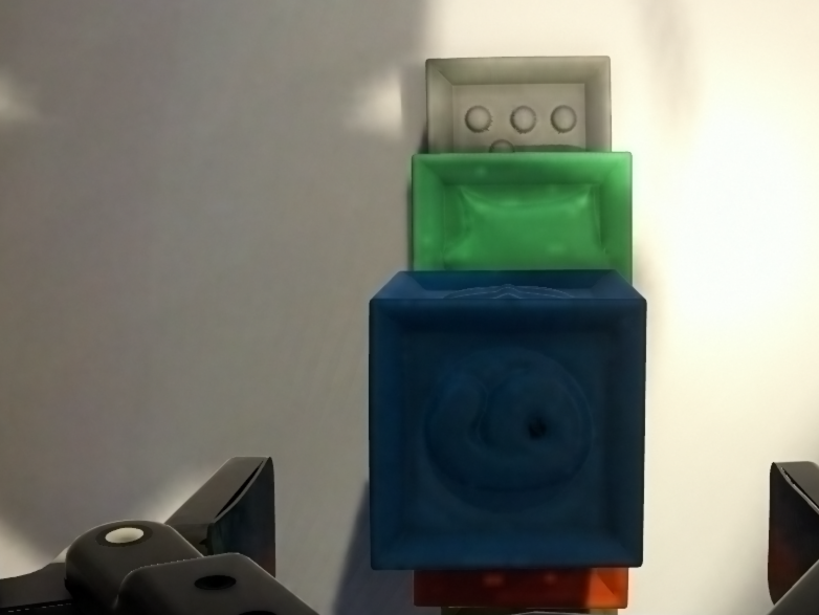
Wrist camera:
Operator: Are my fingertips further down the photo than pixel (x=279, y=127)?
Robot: Yes.
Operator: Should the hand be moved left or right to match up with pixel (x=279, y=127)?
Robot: It's left for pixel (x=279, y=127).
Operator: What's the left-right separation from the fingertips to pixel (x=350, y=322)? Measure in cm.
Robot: My estimate is 5.5 cm left.
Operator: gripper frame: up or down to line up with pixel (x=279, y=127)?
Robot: Go up.
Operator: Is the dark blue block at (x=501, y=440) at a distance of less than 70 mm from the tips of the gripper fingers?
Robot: Yes
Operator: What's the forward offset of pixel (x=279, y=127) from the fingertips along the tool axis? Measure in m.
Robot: 0.198 m in the pointing direction.
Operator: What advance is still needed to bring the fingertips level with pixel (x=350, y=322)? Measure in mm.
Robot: Pixel (x=350, y=322) is 198 mm ahead.
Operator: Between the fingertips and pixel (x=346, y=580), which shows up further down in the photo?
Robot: In the photo, pixel (x=346, y=580) appears further down.
